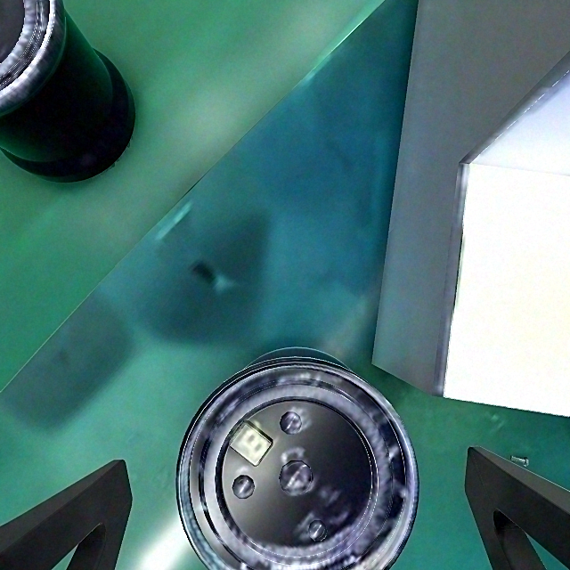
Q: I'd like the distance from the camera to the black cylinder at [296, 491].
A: Depth: 121 mm.
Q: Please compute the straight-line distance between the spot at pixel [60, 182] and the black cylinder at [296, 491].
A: Just about 185 mm.
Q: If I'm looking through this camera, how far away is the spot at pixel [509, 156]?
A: Close to 104 mm.
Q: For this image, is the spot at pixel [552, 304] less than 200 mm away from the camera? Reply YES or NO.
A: YES
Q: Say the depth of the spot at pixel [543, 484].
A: Roughly 79 mm from the viewpoint.
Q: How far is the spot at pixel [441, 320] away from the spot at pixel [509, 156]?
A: It's about 45 mm.
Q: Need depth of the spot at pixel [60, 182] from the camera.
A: Approximately 207 mm.
